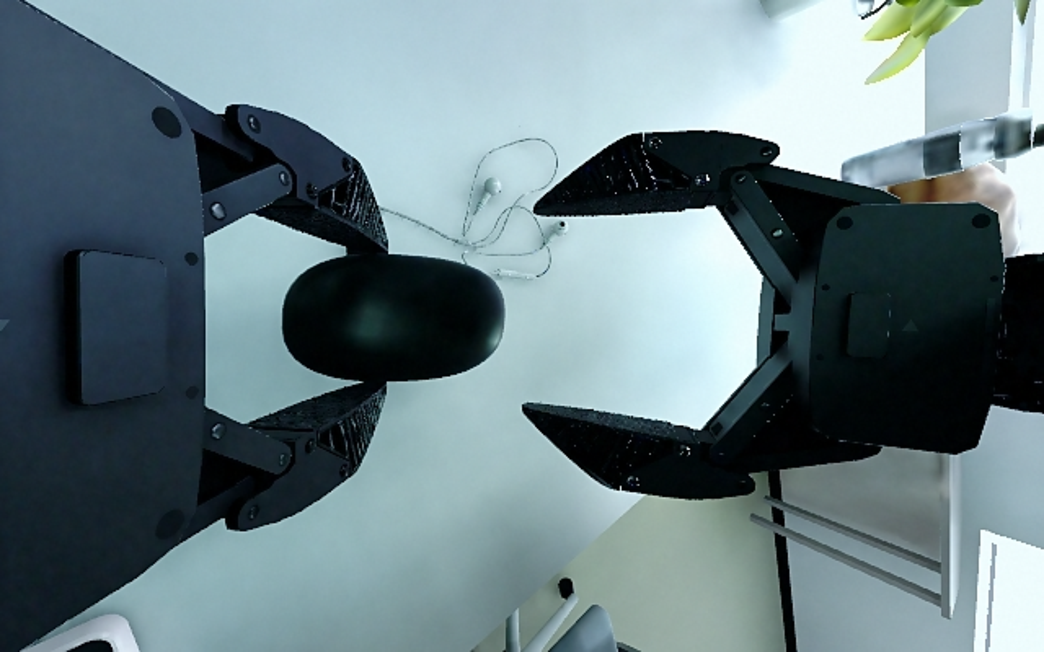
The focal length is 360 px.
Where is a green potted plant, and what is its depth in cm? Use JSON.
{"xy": [933, 17], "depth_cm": 48.1}
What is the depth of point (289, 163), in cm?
10.5
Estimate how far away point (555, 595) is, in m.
1.365
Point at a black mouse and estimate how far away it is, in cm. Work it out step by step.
Pixel: (451, 333)
Edge pixels: (282, 317), (505, 317)
Size in the image = 505 - 282 = 223 px
Real size ≈ 10.3 cm
Depth = focal length × real size / size in the image = 360 × 10.3 / 223 = 16.6 cm
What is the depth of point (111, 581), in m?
0.054
